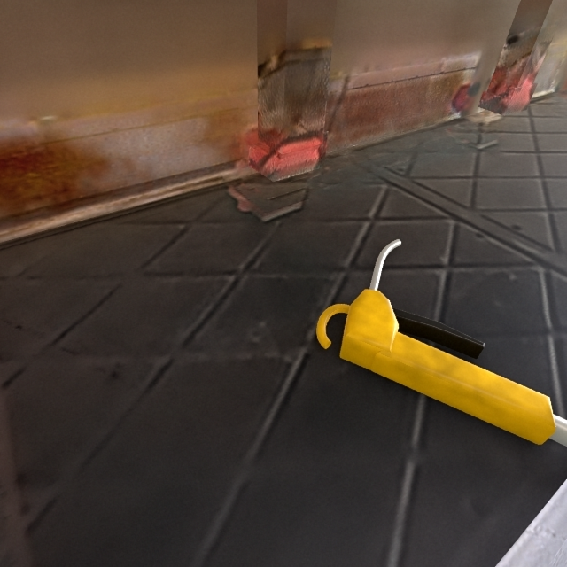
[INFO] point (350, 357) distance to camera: 0.283 m
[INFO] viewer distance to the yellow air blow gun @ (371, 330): 0.272 m
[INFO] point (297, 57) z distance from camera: 0.300 m
